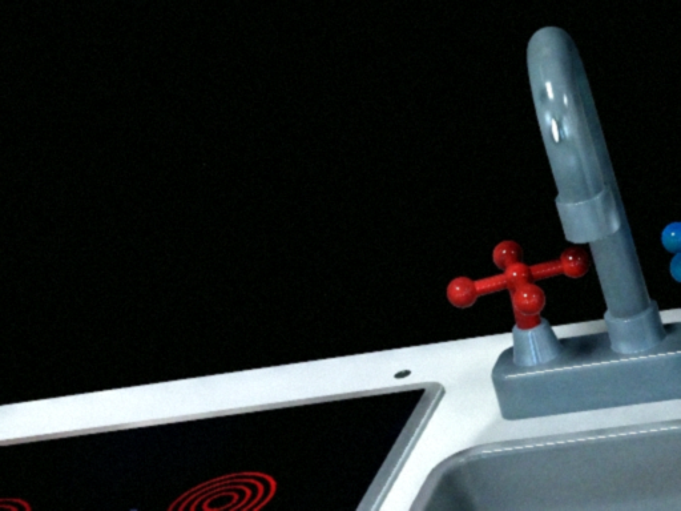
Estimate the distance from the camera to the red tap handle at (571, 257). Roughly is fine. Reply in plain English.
The camera is 105 cm from the red tap handle at (571, 257).
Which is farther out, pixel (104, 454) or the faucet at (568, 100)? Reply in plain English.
Pixel (104, 454) is the more distant one.
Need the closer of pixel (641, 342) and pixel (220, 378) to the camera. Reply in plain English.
Pixel (641, 342) is closest.
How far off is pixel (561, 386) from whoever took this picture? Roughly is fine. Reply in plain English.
Somewhere near 105 cm.
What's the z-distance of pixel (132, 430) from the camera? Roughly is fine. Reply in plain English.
Around 117 cm.
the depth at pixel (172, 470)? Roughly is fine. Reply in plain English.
The camera is 111 cm from pixel (172, 470).
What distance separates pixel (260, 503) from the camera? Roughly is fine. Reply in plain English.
It's 105 cm away.
